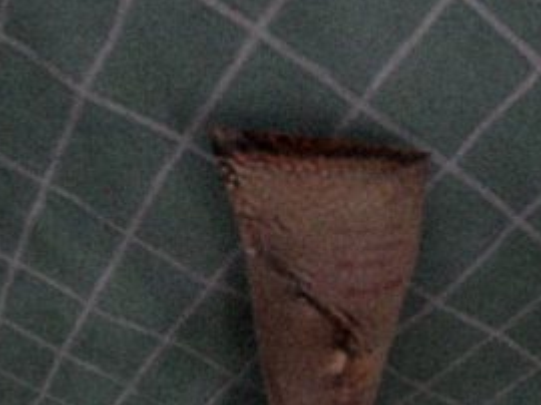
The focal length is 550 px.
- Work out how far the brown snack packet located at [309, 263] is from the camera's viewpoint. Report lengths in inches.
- Roughly 6.8 inches from the viewpoint.
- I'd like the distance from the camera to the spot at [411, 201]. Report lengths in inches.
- Roughly 6.9 inches from the viewpoint.
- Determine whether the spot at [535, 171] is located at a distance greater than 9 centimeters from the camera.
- yes
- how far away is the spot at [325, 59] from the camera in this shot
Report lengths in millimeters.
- I'd say 165 millimeters.
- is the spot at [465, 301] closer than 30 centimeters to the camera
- yes
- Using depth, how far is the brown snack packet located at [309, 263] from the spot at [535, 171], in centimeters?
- About 8.9 centimeters, straight-line.
